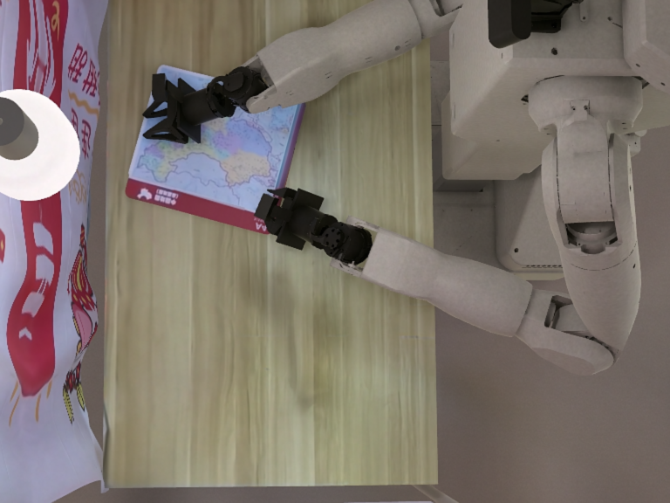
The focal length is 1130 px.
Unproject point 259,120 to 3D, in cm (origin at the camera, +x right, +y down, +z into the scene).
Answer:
(-13.9, -24.2, 208.2)

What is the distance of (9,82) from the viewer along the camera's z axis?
1.437 m

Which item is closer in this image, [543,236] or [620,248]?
[620,248]

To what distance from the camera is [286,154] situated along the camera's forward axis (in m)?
2.079

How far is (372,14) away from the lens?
6.382 ft

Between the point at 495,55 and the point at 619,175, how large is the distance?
22.9 centimetres

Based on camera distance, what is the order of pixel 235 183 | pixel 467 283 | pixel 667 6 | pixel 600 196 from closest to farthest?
pixel 667 6 → pixel 600 196 → pixel 467 283 → pixel 235 183

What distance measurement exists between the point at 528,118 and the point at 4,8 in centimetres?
79.2

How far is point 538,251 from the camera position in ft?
8.124

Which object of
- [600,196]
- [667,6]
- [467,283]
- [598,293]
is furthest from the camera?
[467,283]

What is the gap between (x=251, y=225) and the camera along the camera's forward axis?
206.2 cm

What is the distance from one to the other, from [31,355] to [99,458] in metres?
0.464

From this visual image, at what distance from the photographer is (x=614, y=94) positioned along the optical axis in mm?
1494

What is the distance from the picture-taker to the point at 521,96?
5.248ft

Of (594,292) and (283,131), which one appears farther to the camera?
(283,131)

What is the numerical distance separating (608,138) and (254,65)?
71.0 cm

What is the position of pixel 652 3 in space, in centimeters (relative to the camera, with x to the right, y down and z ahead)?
(38.9, -30.4, 138.4)

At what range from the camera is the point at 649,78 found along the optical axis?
1.450 meters

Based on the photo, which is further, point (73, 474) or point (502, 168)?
point (502, 168)

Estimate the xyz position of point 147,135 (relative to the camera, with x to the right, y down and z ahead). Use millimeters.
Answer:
(-338, -209, 2039)

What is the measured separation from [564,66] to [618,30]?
0.084 meters

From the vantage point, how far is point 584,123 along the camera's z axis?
150.4 centimetres

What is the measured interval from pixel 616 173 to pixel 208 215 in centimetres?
83.0
